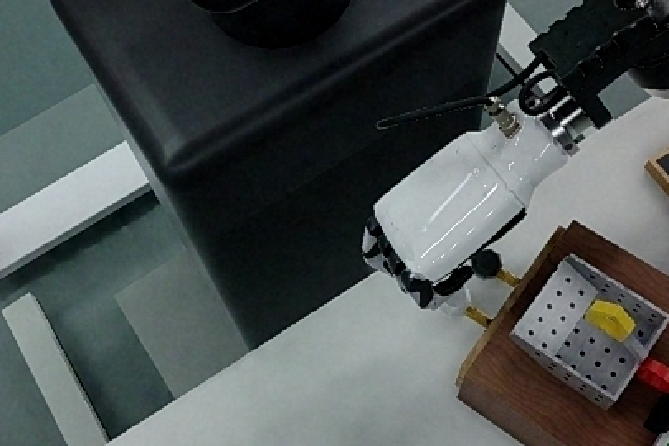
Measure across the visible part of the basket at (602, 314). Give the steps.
Physical size ≈ 7.9 cm
Edges: (573, 389), (637, 294)
Size in the image = √((637 - 573)² + (389 - 294)²) = 115 px
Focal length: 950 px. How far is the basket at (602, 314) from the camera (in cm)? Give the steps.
Distance = focal length × physical size / size in the image = 950 × 7.9 / 115 = 65.3 cm
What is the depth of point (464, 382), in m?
0.697
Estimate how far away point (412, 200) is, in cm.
65.9
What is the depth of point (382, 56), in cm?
89.9
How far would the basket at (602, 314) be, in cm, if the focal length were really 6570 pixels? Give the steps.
Distance = focal length × physical size / size in the image = 6570 × 7.9 / 115 = 451.3 cm
